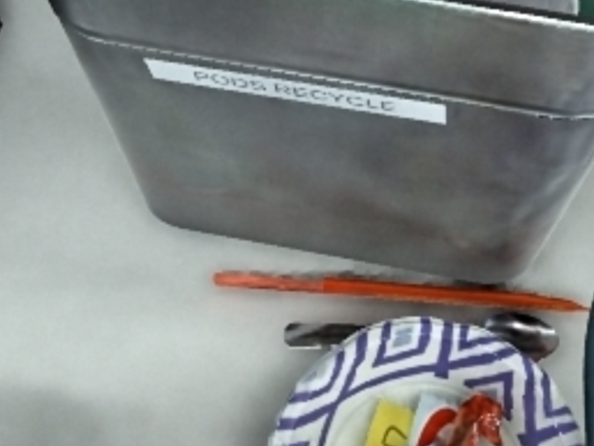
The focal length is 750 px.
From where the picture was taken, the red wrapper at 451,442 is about 36.3 cm away.
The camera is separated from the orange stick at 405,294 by 40.6 cm.
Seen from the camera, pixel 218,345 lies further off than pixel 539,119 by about 13.2 cm.
